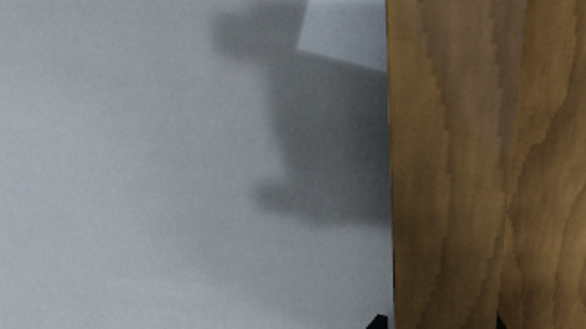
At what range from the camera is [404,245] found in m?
0.064

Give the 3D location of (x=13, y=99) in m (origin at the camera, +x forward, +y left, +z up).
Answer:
(0.112, 0.032, 0.007)

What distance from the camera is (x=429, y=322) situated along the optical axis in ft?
0.227

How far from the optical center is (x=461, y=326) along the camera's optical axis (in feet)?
0.227

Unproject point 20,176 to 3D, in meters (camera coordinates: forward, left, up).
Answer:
(0.120, 0.034, -0.002)

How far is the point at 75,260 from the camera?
12.9cm

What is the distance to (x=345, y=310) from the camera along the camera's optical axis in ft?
0.428

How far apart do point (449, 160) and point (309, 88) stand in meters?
0.049

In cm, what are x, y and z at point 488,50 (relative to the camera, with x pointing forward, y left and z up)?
(5.3, -1.2, 0.7)

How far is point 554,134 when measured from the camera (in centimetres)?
9.9

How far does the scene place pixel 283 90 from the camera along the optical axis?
0.107 meters

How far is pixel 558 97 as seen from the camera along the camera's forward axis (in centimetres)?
9.6

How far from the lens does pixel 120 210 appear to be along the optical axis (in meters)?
0.122
